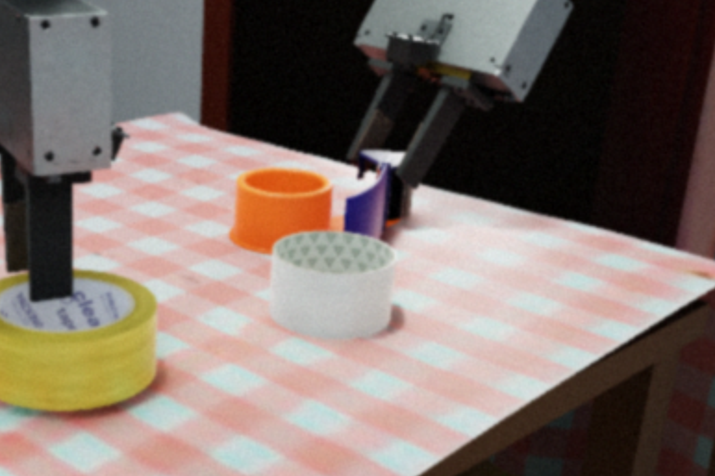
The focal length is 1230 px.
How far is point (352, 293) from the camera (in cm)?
77.5
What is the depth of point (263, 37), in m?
2.412
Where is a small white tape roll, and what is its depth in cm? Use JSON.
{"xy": [319, 304], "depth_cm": 77.9}
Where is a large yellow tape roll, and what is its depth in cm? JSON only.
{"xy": [28, 360], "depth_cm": 68.0}
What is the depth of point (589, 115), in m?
2.007
